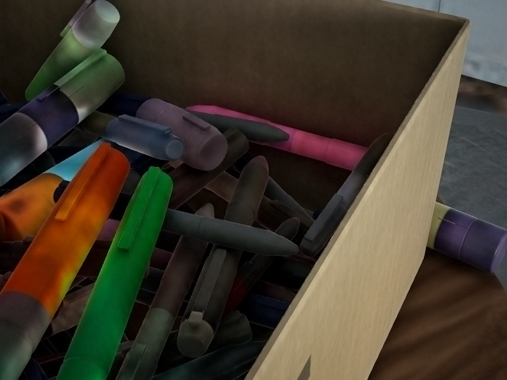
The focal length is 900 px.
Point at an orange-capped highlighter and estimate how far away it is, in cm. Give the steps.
Location: (40, 264)
Edge pixels: (29, 247), (76, 273)
Size in the image = sqrt((76 - 29)**2 + (273 - 247)**2) = 54 px
Real size ~ 1.5 cm
Depth = focal length * real size / size in the image = 900 * 1.5 / 54 = 25.0 cm
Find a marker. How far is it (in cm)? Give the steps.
Location: (32, 138)
Edge pixels: (36, 96), (66, 133)
Size in the image = sqrt((66 - 36)**2 + (133 - 96)**2) = 48 px
Real size ~ 1.7 cm
Depth = focal length * real size / size in the image = 900 * 1.7 / 48 = 31.9 cm
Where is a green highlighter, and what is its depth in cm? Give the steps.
Location: (126, 276)
Edge pixels: (100, 270), (139, 286)
Size in the image = sqrt((139 - 100)**2 + (286 - 270)**2) = 42 px
Real size ~ 1.1 cm
Depth = focal length * real size / size in the image = 900 * 1.1 / 42 = 23.6 cm
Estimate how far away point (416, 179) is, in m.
0.28
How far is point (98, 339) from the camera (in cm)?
22.1
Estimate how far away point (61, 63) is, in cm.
34.4
